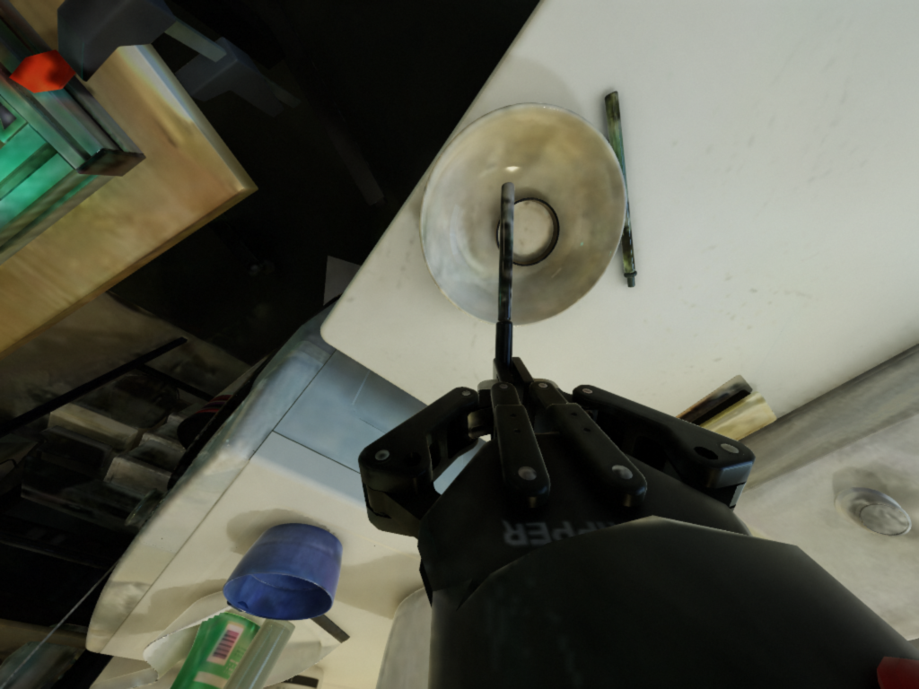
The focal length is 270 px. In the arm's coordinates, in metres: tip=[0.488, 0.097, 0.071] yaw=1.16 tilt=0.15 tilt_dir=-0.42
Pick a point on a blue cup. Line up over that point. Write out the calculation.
Blue cup: at (297, 580)
Spot straight below the gripper: (487, 312)
Error right in the image ~ -0.228 m
Error up in the image ~ -0.310 m
Image right, in the arm's axes = (cos(yaw), sin(yaw)) = (cos(1.16), sin(1.16)) = (0.399, 0.917)
Image up, in the arm's axes = (-sin(yaw), cos(yaw)) = (-0.917, 0.399)
Move = error right * image right + error up * image up = -0.228 * (0.399, 0.917) + (-0.310) * (-0.917, 0.399) = (0.193, -0.333) m
New position = tip + move = (0.488, 0.097) + (0.193, -0.333) = (0.681, -0.236) m
Distance to move = sqrt(0.193**2 + (-0.333)**2) = 0.385 m
Lined up to begin with (within 0.02 m)? 0.385 >= 0.02, so no
